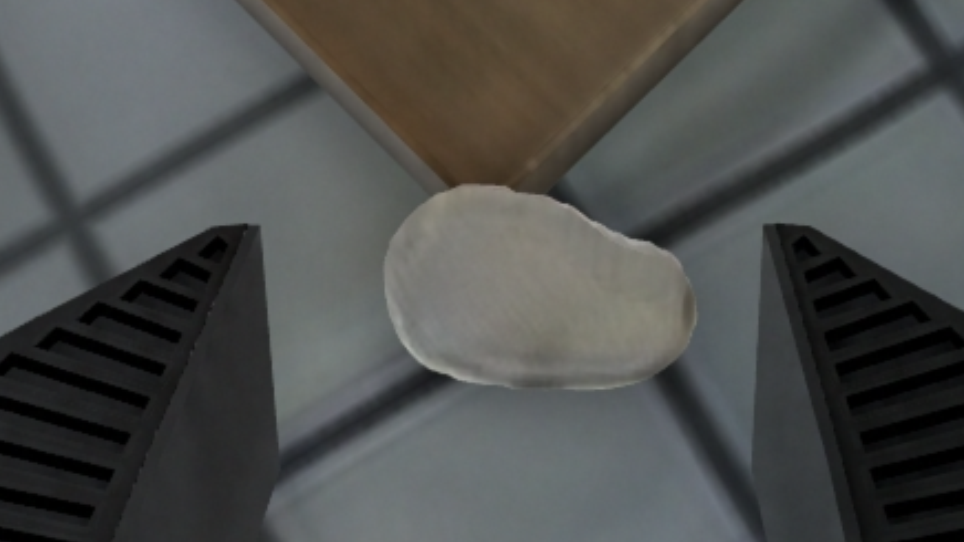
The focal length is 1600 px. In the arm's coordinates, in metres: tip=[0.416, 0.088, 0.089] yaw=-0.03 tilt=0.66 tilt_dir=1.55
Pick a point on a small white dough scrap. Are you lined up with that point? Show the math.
Small white dough scrap: pixel (545, 299)
Spot straight below the gripper: (521, 363)
Error right in the image ≈ 0.003 m
Error up in the image ≈ 0.006 m
Image right, in the arm's axes = (cos(yaw), sin(yaw)) = (cos(-0.03), sin(-0.03)) = (1.000, -0.030)
Image up, in the arm's axes = (-sin(yaw), cos(yaw)) = (0.030, 1.000)
Move = error right * image right + error up * image up = 0.003 * (1.000, -0.030) + 0.006 * (0.030, 1.000) = (0.003, 0.006) m
Goal = tip + move = (0.416, 0.088) + (0.003, 0.006) = (0.419, 0.094) m
Length of the move = sqrt(0.003^2 + 0.006^2) = 0.007 m
Lined up (within 0.02 m)? 0.007 < 0.02, so yes
